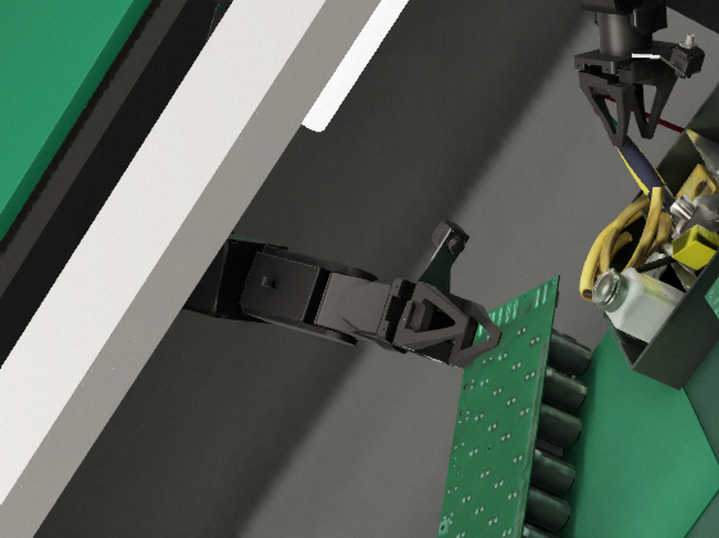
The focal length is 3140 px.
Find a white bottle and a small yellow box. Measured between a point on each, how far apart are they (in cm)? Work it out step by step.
White bottle: pixel (649, 299), depth ≈ 323.1 cm
Small yellow box: pixel (700, 244), depth ≈ 323.4 cm
Difference in the image plane ≈ 7.8 cm
Depth difference = 323.4 - 323.1 = 0.3 cm
Total distance = √(difference in the image plane² + depth difference²) = √(7.8² + 0.3²) = 7.8 cm
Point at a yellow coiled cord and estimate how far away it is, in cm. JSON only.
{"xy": [613, 245], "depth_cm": 338.1}
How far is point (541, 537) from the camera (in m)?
3.338
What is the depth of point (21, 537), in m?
1.949
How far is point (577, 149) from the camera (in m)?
5.198
